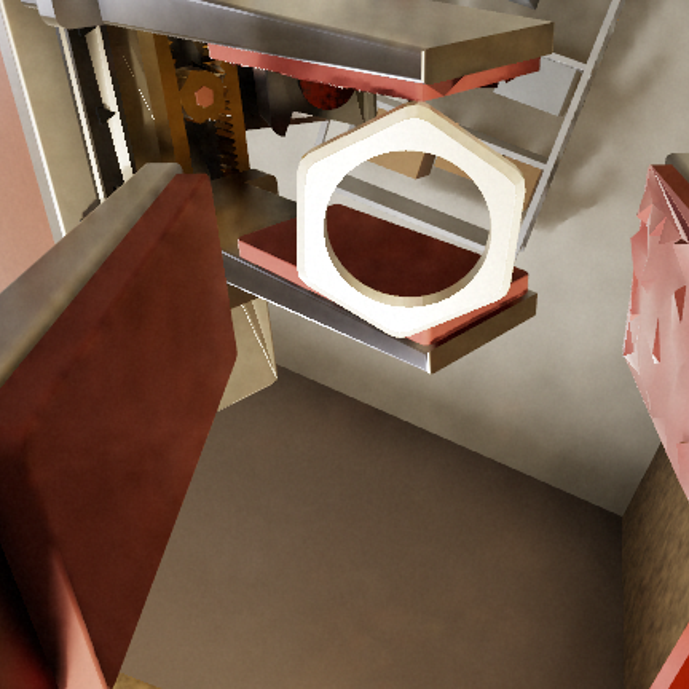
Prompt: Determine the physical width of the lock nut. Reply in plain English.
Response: Something like 3 cm.

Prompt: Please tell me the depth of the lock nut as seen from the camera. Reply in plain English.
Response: Roughly 8 cm.

